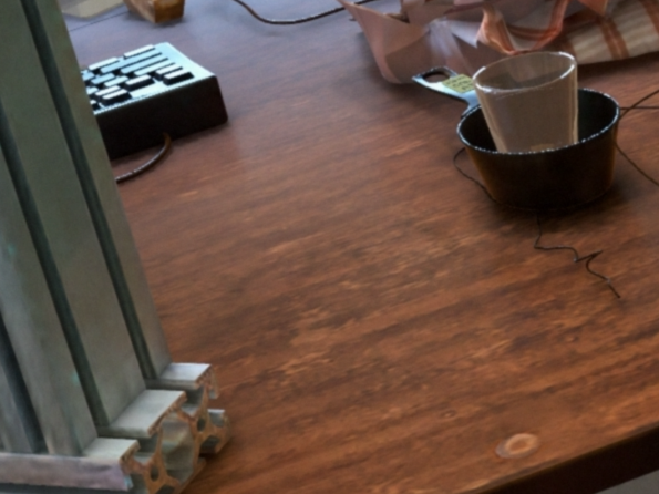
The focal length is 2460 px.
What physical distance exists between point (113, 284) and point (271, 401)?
0.101m

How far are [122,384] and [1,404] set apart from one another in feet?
0.176

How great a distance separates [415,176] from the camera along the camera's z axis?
1320mm

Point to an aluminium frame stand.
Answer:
(72, 279)

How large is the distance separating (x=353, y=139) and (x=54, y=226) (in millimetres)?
390

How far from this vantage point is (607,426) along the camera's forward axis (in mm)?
1033

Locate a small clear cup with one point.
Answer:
[514,106]

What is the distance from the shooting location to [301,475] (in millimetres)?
1057

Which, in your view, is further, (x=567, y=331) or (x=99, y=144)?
(x=567, y=331)

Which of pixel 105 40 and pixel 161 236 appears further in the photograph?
pixel 105 40

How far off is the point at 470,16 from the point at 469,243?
214 millimetres

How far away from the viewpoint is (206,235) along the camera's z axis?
131.5cm

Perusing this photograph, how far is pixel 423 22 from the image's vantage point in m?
1.433

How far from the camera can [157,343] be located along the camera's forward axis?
1087 mm

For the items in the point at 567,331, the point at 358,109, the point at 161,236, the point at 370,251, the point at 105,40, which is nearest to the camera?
the point at 567,331

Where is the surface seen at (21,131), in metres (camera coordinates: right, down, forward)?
(-0.126, -0.047, 1.005)

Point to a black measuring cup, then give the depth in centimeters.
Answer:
[525, 187], 122.9 centimeters

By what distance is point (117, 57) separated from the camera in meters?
1.615

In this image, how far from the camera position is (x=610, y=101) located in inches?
49.46

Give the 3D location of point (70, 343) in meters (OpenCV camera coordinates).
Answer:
(-0.110, 0.041, 1.048)
